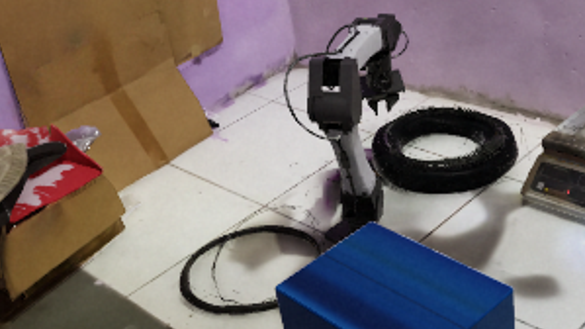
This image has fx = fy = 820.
**Question:** Find the depth of the surface at column 122, row 300.
**Answer:** 5.8 feet

**Question:** Of the surface at column 323, row 279 and the surface at column 200, row 120, which lies nearer to the camera?
**Answer:** the surface at column 323, row 279

**Question:** Find the depth of the surface at column 435, row 282.
**Answer:** 4.4 feet

**Question:** Depth to the surface at column 92, row 249, please.
**Answer:** 6.4 feet

